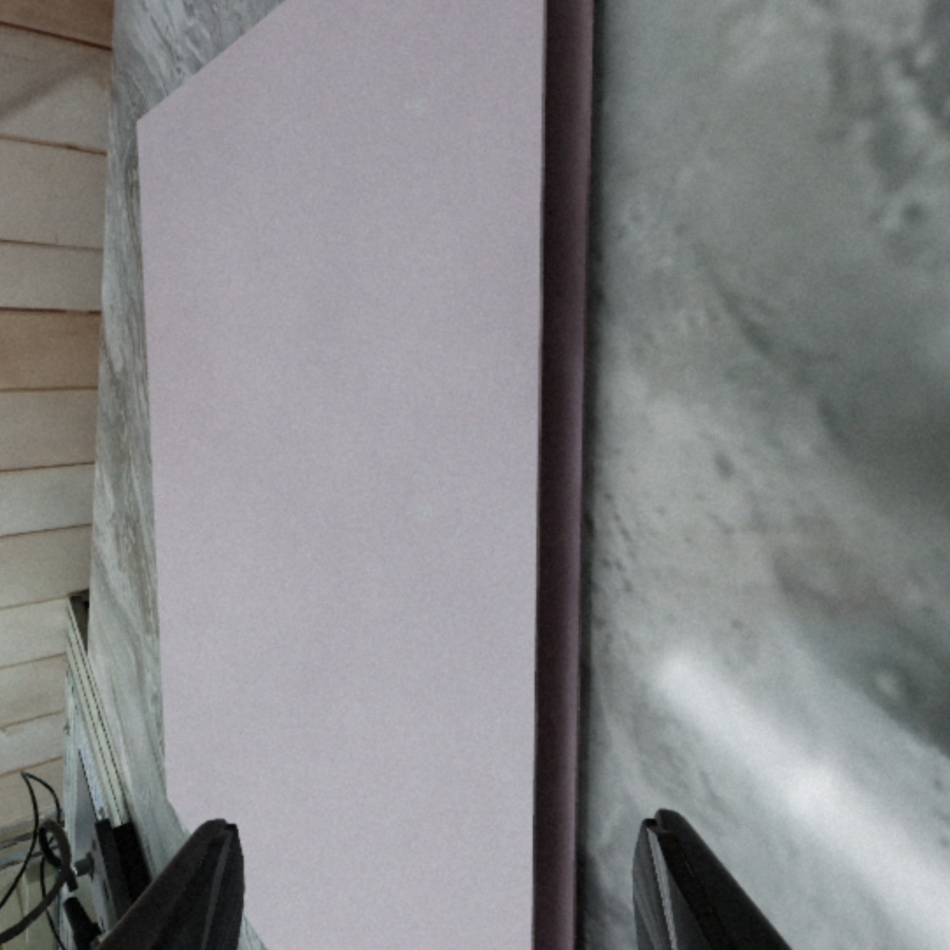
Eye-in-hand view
### Vertically, in the gripper's view, how far is the pink folder seen at x=298, y=295 from the jaws' center line?
(A) 2 inches up
(B) 2 inches down
(A)

### How far is it, along the gripper's heading, from the fingertips to the pink folder seen at x=298, y=295?
(A) 10 inches
(B) 2 inches
(C) 5 inches
(D) 3 inches
(C)

### gripper axis vs the surface at x=391, y=349: inside 0.7 inches?
(A) Yes
(B) No
(B)

### Ignoring left-right and up-down, how far ahead of the fingers along the gripper's pointing direction is the surface at x=391, y=349?
(A) 2 inches
(B) 4 inches
(B)

### I'm aiming for the pink folder seen at x=298, y=295: left or right from here?
(A) right
(B) left
(B)

